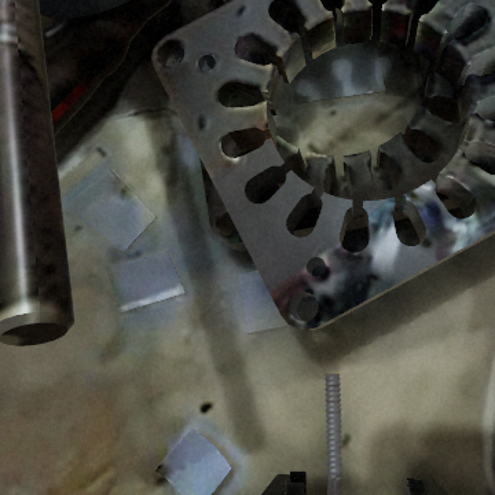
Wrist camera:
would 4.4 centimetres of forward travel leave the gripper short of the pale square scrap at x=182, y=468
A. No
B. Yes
A. No
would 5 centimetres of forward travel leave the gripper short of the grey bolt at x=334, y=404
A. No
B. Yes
A. No
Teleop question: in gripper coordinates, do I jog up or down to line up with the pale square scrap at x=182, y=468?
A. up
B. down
B. down
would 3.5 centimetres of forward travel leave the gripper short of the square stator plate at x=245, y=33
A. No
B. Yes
B. Yes
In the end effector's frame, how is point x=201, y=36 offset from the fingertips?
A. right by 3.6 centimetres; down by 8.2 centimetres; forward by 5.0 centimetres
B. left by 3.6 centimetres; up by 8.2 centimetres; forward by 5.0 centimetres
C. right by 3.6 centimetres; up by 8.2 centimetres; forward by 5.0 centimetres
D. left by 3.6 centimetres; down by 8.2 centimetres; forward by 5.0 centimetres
B. left by 3.6 centimetres; up by 8.2 centimetres; forward by 5.0 centimetres
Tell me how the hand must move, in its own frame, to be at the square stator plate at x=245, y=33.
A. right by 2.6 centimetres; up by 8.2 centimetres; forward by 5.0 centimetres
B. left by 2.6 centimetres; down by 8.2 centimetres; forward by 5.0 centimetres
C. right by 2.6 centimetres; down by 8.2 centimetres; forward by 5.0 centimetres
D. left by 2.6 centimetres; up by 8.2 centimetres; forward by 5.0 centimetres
D. left by 2.6 centimetres; up by 8.2 centimetres; forward by 5.0 centimetres
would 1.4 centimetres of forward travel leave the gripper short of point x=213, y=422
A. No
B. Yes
B. Yes
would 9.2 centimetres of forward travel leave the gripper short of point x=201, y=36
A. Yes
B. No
B. No
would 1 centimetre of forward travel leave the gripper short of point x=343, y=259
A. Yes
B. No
A. Yes
